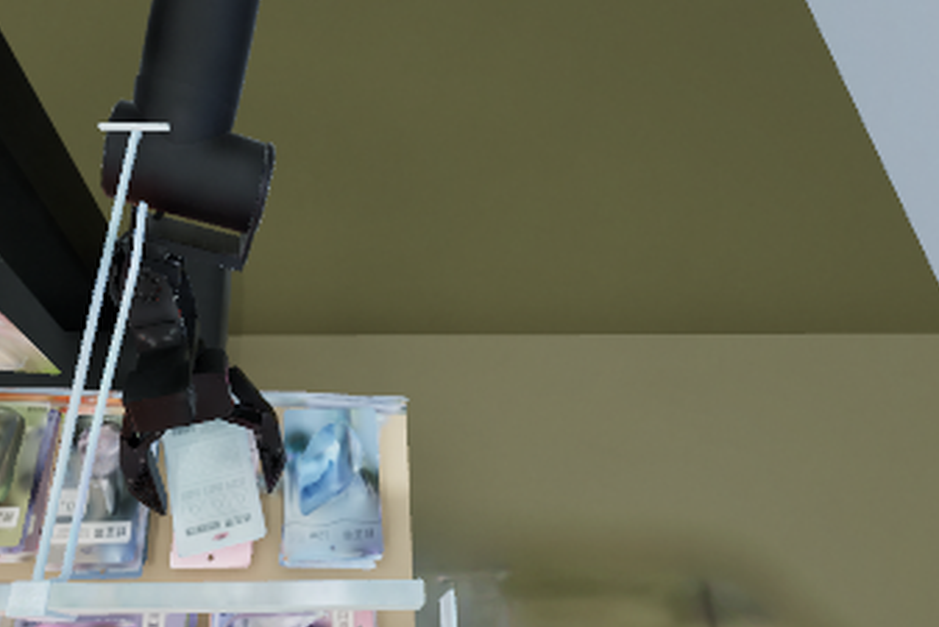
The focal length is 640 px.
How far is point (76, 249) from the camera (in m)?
1.257
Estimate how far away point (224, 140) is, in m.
0.496
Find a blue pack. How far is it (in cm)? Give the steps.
Location: (344, 469)
Endpoints: (284, 486), (378, 482)
Apparent size = sqrt((378 - 284)^2 + (486 - 482)^2) = 94 px
Actual size ≈ 9.8 cm
Depth = focal length * actual size / apparent size = 640 * 9.8 / 94 = 66.7 cm
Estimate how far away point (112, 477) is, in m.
0.631
